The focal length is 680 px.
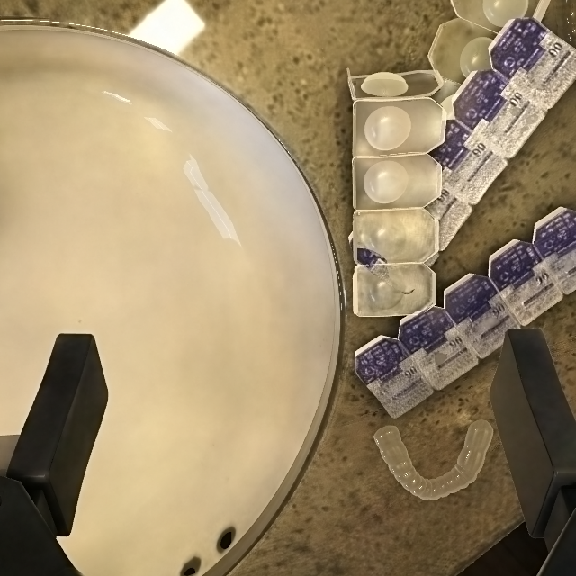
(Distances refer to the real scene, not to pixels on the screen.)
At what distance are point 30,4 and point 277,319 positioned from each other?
0.237 meters

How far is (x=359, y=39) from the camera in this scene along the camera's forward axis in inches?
13.37

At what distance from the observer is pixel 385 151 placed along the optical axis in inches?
13.27

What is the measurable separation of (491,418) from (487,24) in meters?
0.217

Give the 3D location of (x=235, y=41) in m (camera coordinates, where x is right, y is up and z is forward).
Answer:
(-0.026, 0.121, 0.335)

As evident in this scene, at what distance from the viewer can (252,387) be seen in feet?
1.555

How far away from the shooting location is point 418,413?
391 mm

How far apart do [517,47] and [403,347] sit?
6.43 inches

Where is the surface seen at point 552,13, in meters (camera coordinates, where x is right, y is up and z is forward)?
(0.135, 0.140, 0.346)

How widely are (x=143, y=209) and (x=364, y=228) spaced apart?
0.192m

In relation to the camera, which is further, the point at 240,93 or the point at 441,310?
the point at 441,310

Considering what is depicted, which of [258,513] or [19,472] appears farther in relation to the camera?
[258,513]

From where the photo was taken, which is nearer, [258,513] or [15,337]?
[258,513]

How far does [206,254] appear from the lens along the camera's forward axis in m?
0.480

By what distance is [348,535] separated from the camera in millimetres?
406

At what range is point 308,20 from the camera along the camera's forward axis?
33.5 cm

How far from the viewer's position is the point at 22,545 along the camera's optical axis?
102 millimetres
